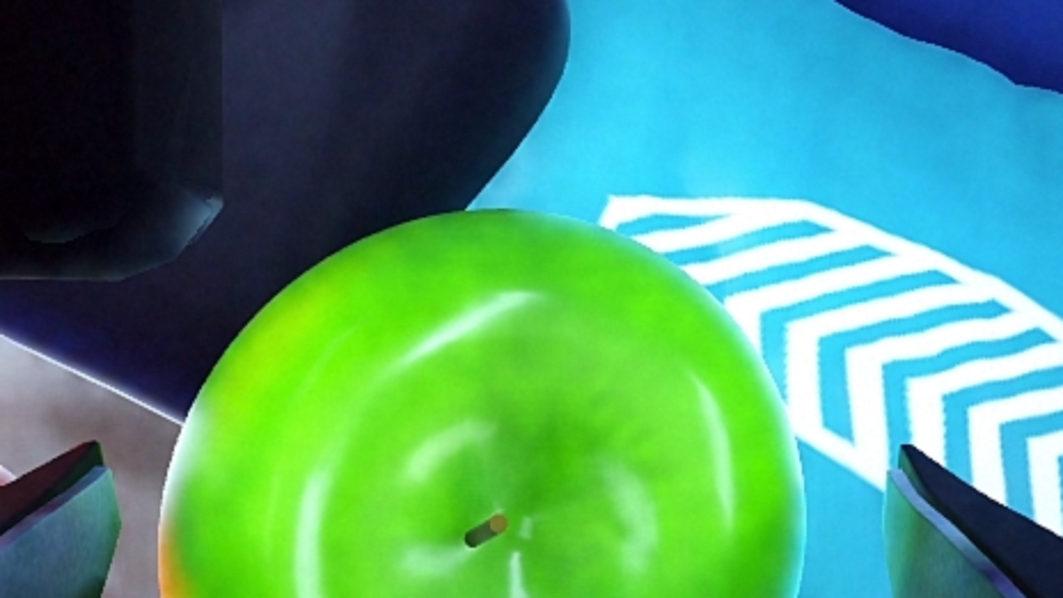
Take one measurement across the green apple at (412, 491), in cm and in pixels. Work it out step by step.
Actual size ≈ 7.2 cm
Endpoints: (174, 452), (803, 557)
Size in the image = √((803 − 174)² + (557 − 452)²) = 638 px
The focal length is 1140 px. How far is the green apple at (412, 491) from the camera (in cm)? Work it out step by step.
Distance from the camera = focal length × actual size ÷ size in the image = 1140 × 7.2 ÷ 638 = 12.9 cm
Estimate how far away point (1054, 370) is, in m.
0.20
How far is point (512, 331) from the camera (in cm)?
12.2
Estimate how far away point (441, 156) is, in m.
0.17
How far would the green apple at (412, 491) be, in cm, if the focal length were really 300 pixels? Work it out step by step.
Distance from the camera = focal length × actual size ÷ size in the image = 300 × 7.2 ÷ 638 = 3.4 cm
